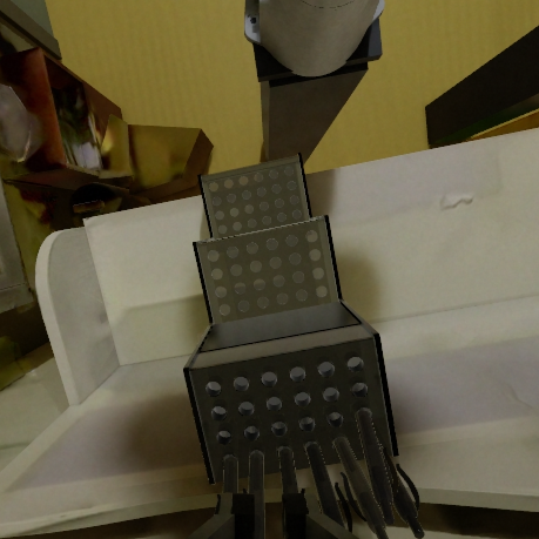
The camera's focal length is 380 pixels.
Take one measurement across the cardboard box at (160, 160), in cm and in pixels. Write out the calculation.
Physical span ≈ 39.1 cm
Edges: (100, 151), (204, 168)
Span in the image = sqrt((204 - 100)^2 + (168 - 151)^2) = 105 px
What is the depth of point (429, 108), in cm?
140.3
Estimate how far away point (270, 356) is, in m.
0.267
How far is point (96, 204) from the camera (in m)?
1.088
